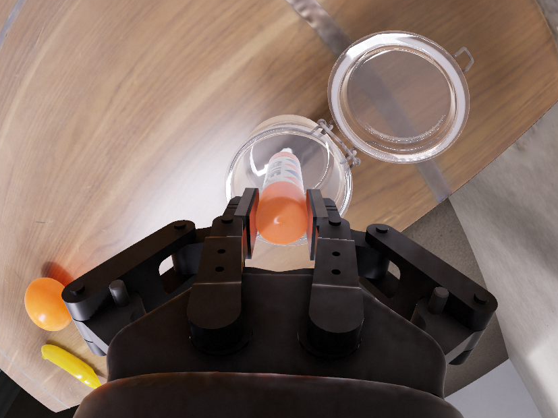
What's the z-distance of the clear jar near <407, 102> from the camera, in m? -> 0.148 m
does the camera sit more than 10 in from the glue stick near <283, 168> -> No
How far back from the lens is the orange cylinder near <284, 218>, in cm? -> 14.3 cm
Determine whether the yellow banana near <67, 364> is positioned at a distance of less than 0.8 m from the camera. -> Yes
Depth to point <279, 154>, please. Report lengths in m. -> 0.227 m
